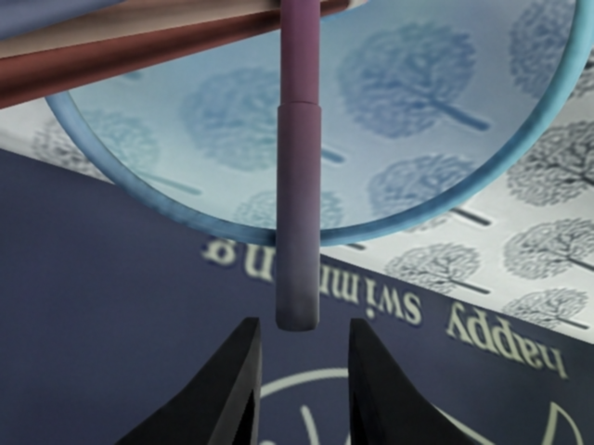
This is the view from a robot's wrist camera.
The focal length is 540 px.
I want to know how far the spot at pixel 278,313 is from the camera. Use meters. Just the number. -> 0.111
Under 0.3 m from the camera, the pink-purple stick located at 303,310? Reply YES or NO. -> YES
